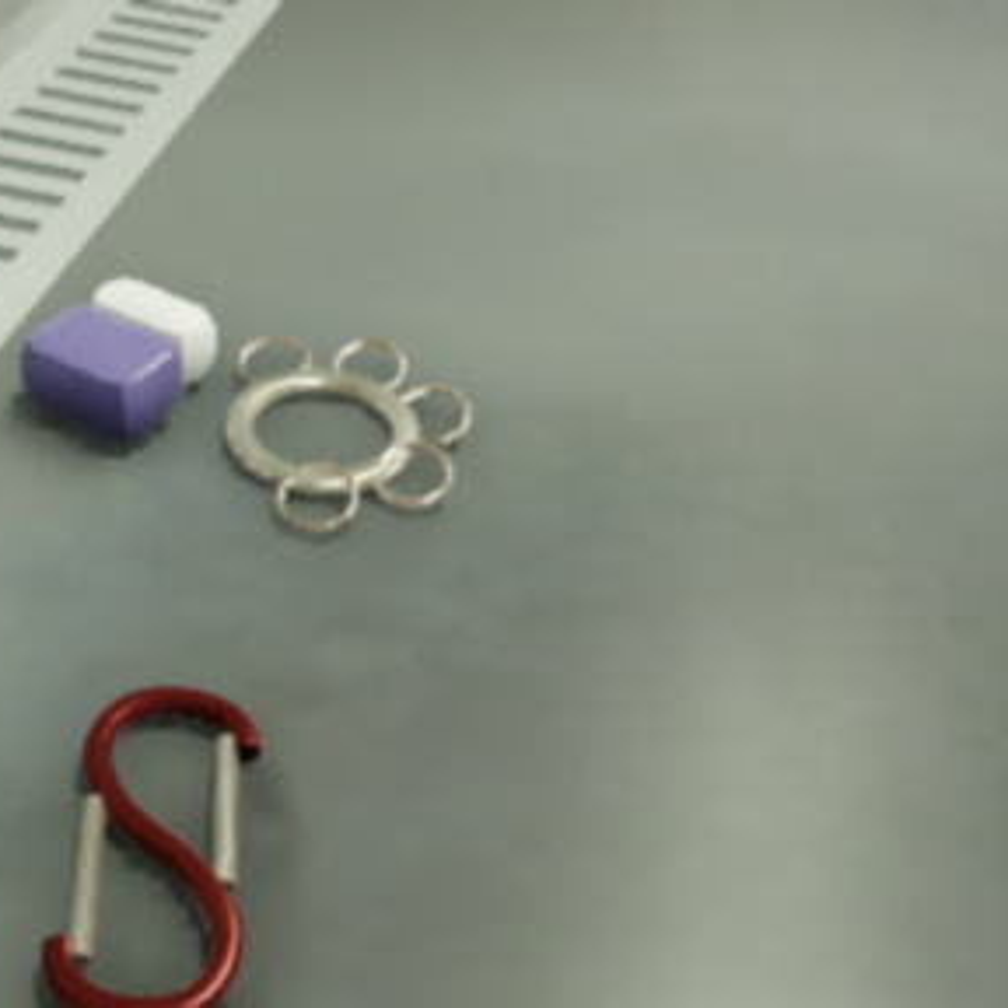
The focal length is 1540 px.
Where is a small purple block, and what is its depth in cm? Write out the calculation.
Pixel: (131, 341)
Endpoints: (58, 415), (176, 297)
Apparent span = √((176 - 58)² + (415 - 297)²) = 167 px
Actual span ≈ 2.9 cm
Distance from the camera = focal length · actual span / apparent span = 1540 · 2.9 / 167 = 26.7 cm
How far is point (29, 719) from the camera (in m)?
0.206
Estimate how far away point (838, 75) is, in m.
0.400
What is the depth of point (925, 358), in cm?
29.8
